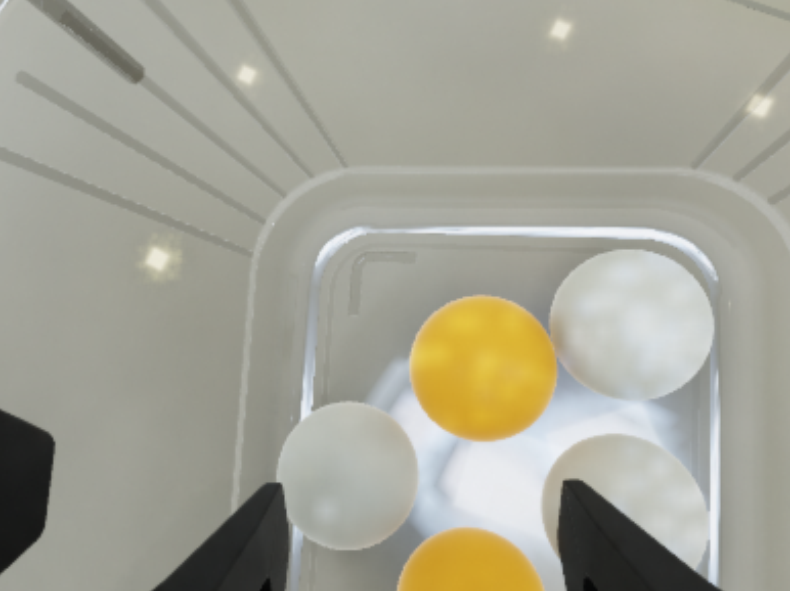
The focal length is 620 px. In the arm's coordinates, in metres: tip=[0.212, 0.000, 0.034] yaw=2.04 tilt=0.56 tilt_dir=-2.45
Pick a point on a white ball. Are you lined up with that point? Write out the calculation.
White ball: pixel (617, 309)
Spot straight below the gripper: (453, 439)
Offset right in the picture ≈ 0.043 m
Offset up in the picture ≈ 0.036 m
Picture right, in the arm's axes = (cos(yaw), sin(yaw)) = (cos(2.04), sin(2.04)) = (-0.452, 0.892)
Picture up, in the arm's axes = (-sin(yaw), cos(yaw)) = (-0.892, -0.452)
Move = offset right × picture right + offset up × picture up = 0.043 × (-0.452, 0.892) + 0.036 × (-0.892, -0.452) = (-0.052, 0.022) m
Target = tip + move = (0.212, 0.000) + (-0.052, 0.022) = (0.160, 0.022) m
Length of the move = √((-0.052)² + 0.022²) = 0.056 m
Lined up (within 0.02 m)? 0.056 ≥ 0.02, so no
